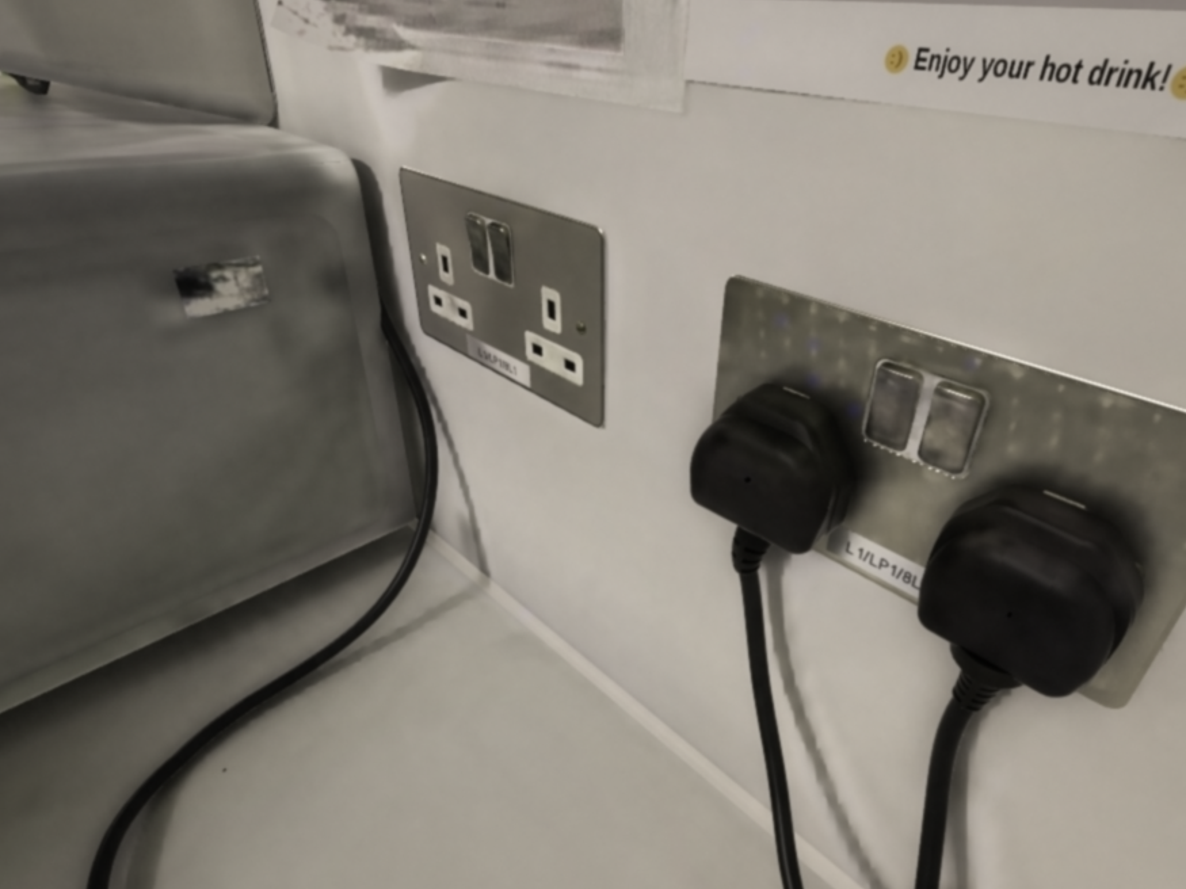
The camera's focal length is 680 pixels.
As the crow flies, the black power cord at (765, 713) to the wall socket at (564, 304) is 18.0 centimeters.
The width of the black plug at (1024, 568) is 5.2 centimeters.
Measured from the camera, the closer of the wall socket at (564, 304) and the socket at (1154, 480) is the socket.
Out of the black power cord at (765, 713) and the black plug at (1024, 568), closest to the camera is the black plug.
